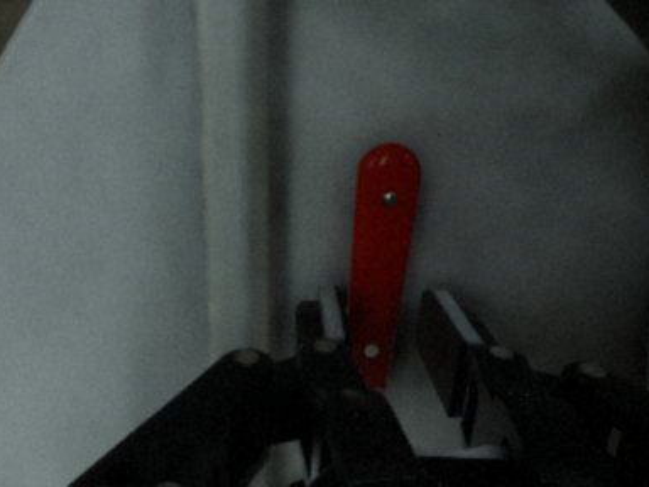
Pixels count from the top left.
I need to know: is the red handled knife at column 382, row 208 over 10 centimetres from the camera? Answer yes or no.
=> yes
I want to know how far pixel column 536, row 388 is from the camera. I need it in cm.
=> Approximately 11.3 centimetres.
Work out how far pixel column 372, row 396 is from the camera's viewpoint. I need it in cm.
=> Approximately 9.7 centimetres.
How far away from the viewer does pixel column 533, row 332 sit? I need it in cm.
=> The camera is 18.2 centimetres from pixel column 533, row 332.
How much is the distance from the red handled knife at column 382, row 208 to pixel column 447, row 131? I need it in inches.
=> About 1.2 inches apart.
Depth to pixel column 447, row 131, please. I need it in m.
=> 0.159 metres, roughly.
